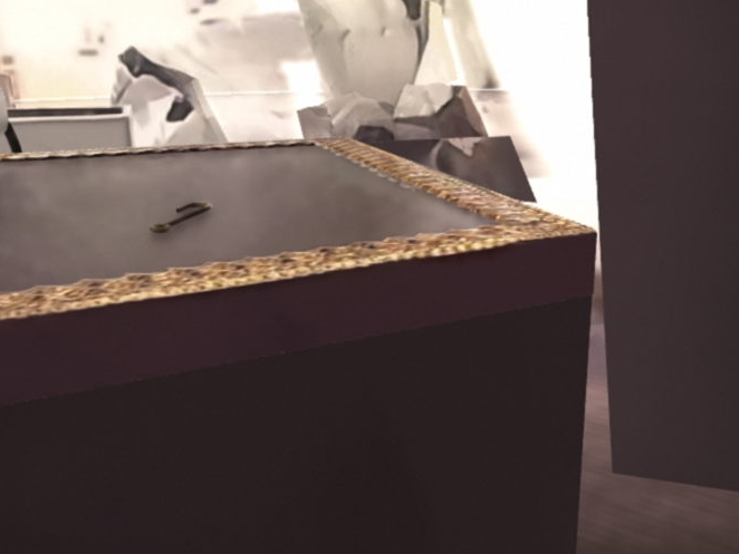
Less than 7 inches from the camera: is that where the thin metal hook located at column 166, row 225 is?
No.
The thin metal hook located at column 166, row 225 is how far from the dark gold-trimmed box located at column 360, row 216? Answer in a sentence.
I'd say 3.0 inches.
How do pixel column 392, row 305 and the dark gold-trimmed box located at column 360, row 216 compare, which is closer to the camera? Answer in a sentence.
That would be pixel column 392, row 305.
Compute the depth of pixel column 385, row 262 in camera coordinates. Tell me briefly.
Somewhere near 11.3 inches.
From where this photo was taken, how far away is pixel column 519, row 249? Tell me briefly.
Somewhere near 12.3 inches.
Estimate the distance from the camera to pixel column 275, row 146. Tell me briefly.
21.6 inches from the camera.
